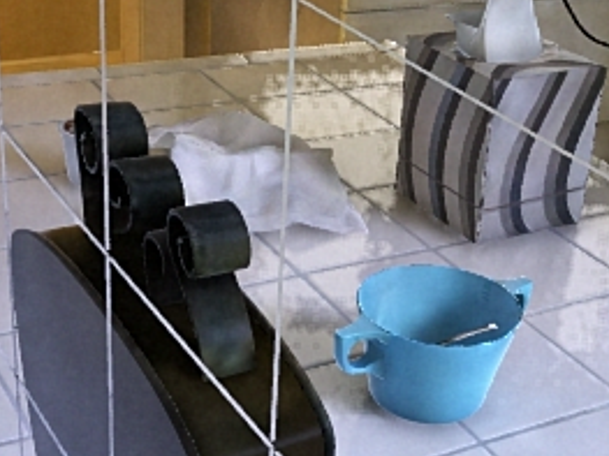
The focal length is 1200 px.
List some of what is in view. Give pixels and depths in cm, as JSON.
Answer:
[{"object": "light blue cup", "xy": [450, 295], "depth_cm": 73.8}]

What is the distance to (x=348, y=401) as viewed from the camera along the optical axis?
2.331 ft

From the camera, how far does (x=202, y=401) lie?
0.384 meters

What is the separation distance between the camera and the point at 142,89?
1.177 meters

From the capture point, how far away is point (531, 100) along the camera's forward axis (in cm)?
87.5

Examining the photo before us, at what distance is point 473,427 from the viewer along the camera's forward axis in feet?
2.271

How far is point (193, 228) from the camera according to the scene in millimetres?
376

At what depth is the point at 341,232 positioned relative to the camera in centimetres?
91.3

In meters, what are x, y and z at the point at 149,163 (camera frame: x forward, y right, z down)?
(0.425, -0.053, -0.022)

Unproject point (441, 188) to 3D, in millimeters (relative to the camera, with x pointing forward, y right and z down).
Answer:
(936, 107, -31)

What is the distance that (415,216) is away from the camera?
3.127ft
